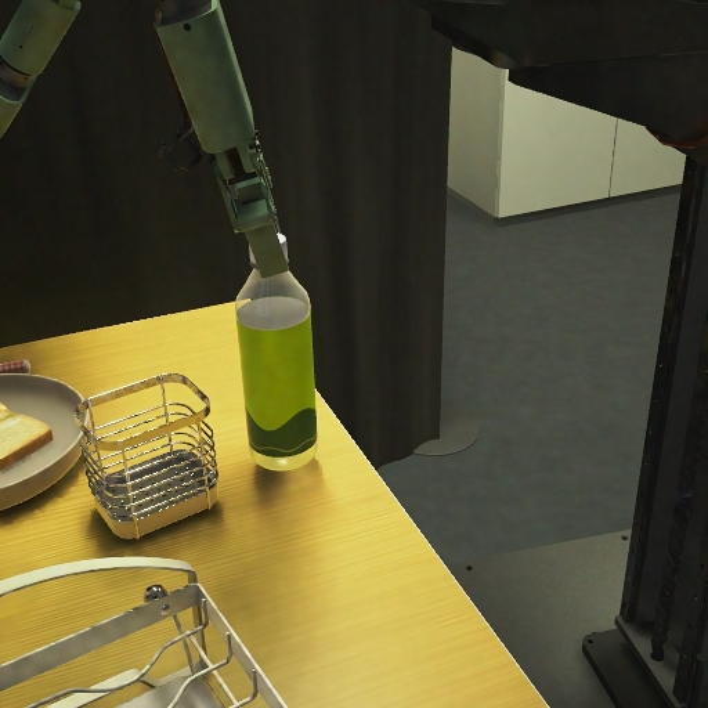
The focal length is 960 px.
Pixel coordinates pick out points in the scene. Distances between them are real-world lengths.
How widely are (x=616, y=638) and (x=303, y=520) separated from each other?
1.737ft

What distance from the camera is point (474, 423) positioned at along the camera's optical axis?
2255 mm

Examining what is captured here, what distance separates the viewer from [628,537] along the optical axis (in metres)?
1.338

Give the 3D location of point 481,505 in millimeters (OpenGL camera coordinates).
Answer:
(266, -315, -2004)

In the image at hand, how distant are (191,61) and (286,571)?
0.393m

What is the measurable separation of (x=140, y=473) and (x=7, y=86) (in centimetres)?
40.6

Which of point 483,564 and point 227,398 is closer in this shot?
point 227,398

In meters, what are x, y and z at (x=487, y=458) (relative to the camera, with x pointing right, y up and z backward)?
(0.298, -0.233, -2.148)

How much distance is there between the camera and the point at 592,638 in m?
1.158

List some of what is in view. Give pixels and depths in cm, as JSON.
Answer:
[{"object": "green label drink bottle", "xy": [266, 364], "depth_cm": 80.3}, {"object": "wire dish rack", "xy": [187, 596], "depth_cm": 63.2}, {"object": "wire cutlery basket", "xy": [195, 490], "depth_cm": 81.1}]

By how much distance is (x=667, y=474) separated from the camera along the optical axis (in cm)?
101.8

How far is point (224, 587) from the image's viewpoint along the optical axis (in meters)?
0.753

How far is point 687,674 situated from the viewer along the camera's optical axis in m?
0.997

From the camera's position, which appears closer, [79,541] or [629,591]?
[79,541]

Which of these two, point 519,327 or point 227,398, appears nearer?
point 227,398

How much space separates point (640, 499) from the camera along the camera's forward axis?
3.409 ft

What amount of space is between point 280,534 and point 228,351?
326 mm

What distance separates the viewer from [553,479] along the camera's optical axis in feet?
6.809
